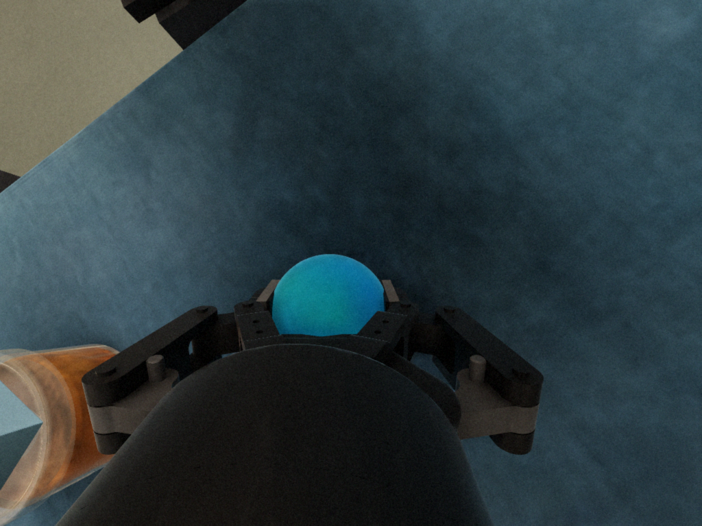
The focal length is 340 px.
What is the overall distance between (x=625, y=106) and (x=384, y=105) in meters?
0.138

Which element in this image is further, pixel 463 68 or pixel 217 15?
pixel 217 15

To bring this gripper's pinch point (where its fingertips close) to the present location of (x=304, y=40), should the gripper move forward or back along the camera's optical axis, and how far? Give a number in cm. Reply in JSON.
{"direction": "forward", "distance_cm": 4.2}

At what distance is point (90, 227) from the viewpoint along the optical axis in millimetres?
251

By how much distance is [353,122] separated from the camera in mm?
224

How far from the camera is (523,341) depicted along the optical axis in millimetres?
190

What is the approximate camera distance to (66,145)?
0.265m

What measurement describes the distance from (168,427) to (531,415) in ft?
0.313

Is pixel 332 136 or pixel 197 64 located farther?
pixel 197 64

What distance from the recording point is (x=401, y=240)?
0.209 meters

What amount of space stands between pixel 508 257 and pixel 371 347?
130 millimetres

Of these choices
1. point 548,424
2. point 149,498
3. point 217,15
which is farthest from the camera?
point 217,15

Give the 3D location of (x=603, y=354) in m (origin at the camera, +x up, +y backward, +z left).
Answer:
(-0.049, -0.182, -0.135)

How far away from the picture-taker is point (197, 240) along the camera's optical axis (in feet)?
0.768

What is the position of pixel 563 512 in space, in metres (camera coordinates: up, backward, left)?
(-0.129, -0.177, -0.110)

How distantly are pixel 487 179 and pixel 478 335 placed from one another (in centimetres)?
11.6

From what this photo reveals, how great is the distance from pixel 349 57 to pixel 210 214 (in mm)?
142

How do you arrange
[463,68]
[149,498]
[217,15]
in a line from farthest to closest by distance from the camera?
[217,15] > [463,68] > [149,498]

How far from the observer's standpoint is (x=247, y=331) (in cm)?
11.7

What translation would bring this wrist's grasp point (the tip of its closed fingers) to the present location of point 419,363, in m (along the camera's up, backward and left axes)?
(-0.038, -0.002, -0.051)

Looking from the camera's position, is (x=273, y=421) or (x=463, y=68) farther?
(x=463, y=68)

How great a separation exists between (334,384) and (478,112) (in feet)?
0.680

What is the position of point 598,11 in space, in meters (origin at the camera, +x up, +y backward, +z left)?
(0.150, -0.205, -0.148)

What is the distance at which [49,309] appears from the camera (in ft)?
0.817

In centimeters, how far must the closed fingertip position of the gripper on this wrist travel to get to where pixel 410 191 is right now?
8.2

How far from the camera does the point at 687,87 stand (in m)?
0.191

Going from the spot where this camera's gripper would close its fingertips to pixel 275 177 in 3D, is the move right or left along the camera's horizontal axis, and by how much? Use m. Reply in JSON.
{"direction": "left", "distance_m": 0.039}
